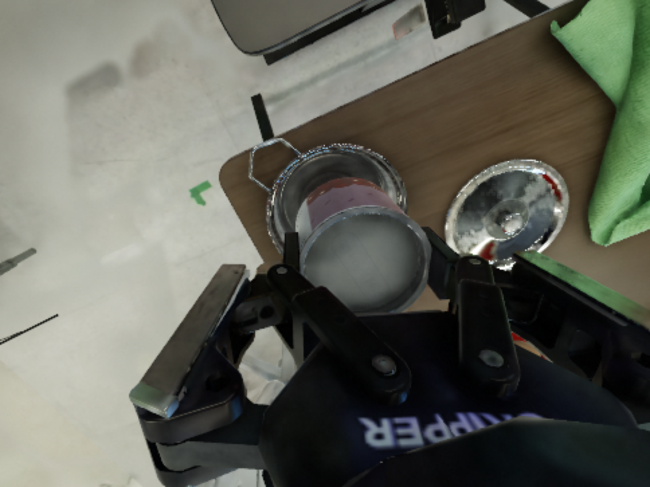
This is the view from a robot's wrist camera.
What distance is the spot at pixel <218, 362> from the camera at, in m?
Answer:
The camera is 0.078 m from the spot at pixel <218, 362>.
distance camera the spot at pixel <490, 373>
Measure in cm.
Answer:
About 7.3 cm from the camera.
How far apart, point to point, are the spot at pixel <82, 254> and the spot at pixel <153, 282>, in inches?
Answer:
Approximately 9.9 in.
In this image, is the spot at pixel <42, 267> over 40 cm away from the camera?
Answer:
Yes
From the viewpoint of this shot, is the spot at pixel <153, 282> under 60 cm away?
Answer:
No
